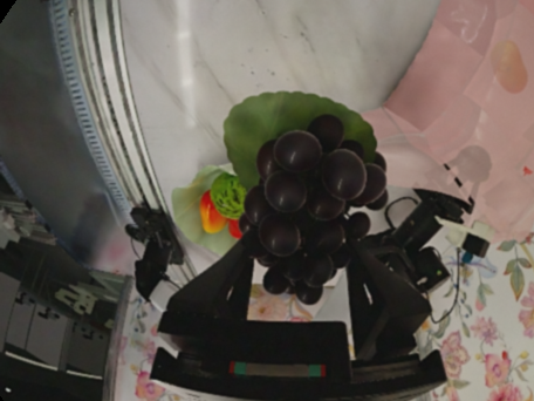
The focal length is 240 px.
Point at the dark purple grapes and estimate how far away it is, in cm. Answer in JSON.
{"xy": [287, 205], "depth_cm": 10.0}
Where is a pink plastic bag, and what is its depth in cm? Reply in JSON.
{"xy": [528, 109], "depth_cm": 12.9}
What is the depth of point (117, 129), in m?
0.290
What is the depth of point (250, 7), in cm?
18.6
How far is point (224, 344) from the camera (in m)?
0.067
